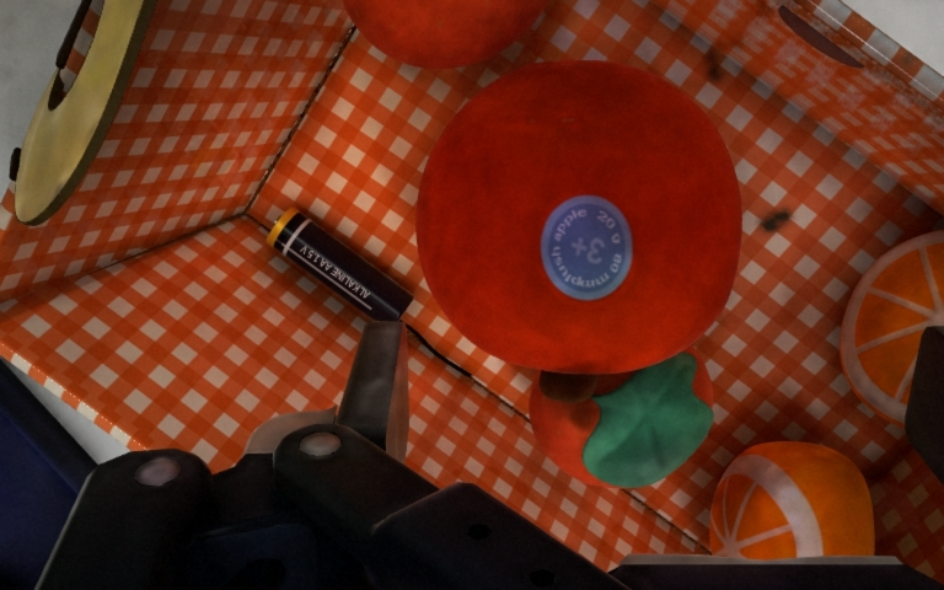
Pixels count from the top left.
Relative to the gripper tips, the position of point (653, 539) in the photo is lower.
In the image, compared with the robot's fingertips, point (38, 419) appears lower.
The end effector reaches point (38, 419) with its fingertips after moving 197 mm to the left, 107 mm down and 153 mm forward.
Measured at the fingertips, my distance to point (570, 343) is 50 mm.
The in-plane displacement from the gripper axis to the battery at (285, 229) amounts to 92 mm to the left and 21 mm down.
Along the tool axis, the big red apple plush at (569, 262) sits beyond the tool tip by 44 mm.
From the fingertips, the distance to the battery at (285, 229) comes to 156 mm.
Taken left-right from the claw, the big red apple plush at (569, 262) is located 10 mm to the left.
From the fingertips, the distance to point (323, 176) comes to 159 mm.
